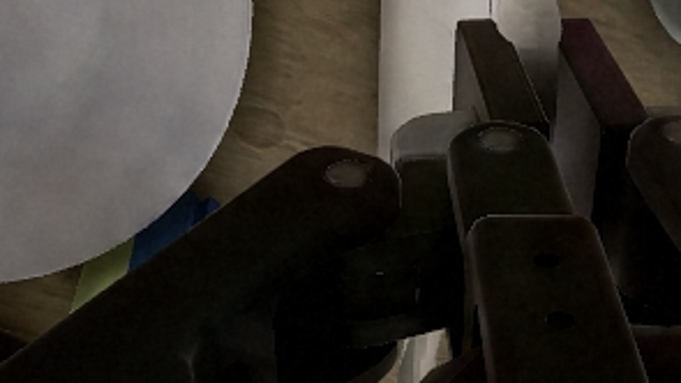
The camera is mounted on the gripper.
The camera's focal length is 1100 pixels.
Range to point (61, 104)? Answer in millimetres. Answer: 293 mm
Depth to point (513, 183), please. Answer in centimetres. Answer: 11.9 cm
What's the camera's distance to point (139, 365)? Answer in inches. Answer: 3.7 in
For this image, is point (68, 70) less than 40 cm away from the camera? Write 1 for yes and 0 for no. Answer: 1
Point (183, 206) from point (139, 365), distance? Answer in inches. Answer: 8.4 in
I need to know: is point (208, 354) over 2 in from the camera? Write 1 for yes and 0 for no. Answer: 1
